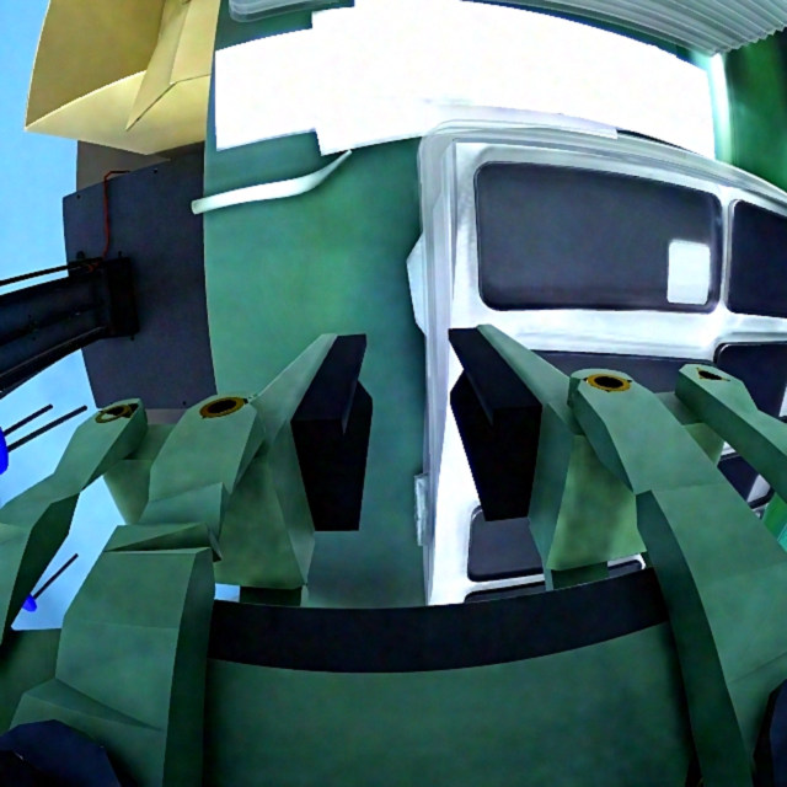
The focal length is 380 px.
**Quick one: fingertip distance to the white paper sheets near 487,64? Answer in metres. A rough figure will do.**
0.22

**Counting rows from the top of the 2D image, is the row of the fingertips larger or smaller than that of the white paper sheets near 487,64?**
larger

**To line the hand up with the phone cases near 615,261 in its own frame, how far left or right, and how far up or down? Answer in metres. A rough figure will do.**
right: 0.12 and up: 0.03

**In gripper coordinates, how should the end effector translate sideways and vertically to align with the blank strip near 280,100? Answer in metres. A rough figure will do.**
left: 0.08 and up: 0.14

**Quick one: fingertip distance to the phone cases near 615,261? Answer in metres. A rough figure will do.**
0.17

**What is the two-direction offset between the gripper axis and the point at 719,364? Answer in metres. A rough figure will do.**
right: 0.24 and down: 0.03

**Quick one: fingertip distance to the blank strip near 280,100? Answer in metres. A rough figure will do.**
0.22

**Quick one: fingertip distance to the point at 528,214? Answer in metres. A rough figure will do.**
0.14

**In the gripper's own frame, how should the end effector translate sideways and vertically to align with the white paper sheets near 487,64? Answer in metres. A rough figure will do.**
right: 0.06 and up: 0.16

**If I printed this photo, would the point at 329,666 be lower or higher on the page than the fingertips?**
lower

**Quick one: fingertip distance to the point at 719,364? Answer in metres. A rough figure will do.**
0.26

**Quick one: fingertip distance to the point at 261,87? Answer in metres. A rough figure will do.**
0.23

